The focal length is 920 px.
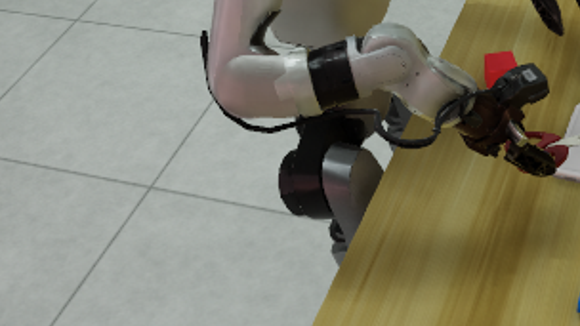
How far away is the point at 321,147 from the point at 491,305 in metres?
0.298

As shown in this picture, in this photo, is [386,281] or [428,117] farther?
[386,281]

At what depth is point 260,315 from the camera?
1.905m

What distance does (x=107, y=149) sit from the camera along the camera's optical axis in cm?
237.9

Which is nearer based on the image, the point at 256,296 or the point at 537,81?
the point at 537,81

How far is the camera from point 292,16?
1017 mm

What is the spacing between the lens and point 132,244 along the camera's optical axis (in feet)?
6.936

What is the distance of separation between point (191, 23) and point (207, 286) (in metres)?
1.032

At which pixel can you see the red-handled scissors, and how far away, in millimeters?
(550, 140), 993 millimeters

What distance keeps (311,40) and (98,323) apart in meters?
1.104

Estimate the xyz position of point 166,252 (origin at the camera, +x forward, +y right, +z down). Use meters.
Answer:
(2.079, -0.272, 0.199)

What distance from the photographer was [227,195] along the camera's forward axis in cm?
218.5

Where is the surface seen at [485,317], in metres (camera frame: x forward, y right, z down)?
(0.934, 0.201, 0.159)

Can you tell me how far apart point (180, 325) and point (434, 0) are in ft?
4.169

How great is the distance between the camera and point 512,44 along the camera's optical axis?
1.264 meters

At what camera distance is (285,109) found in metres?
0.877

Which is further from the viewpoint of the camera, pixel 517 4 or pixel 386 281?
pixel 517 4

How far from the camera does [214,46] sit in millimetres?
885
